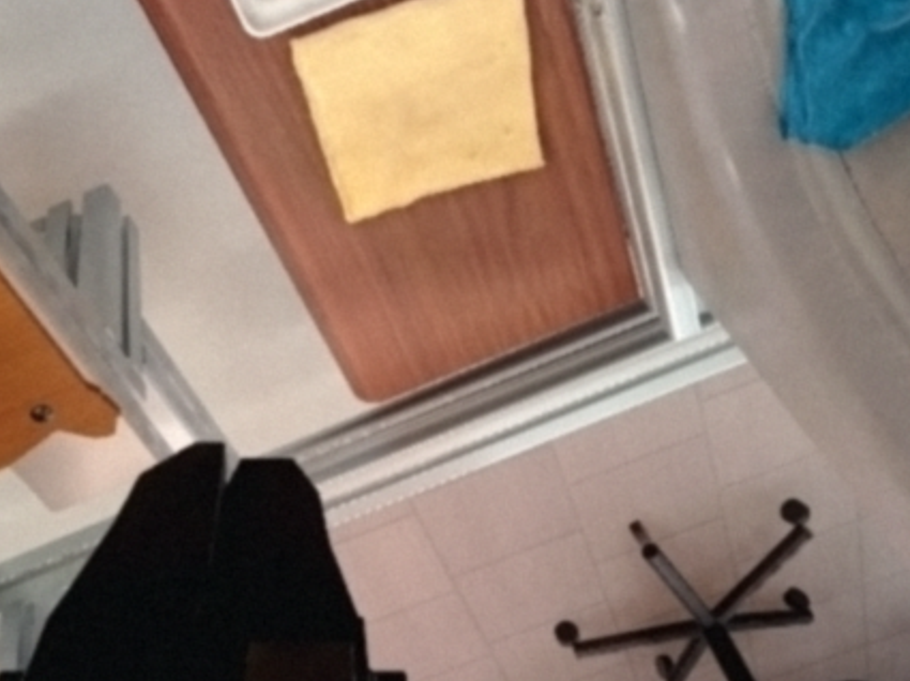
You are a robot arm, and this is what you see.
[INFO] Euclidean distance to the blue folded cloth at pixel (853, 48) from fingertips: 300mm
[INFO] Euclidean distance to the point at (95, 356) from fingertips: 287mm
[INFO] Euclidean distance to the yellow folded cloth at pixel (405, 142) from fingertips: 334mm
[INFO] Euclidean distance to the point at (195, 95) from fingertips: 318mm
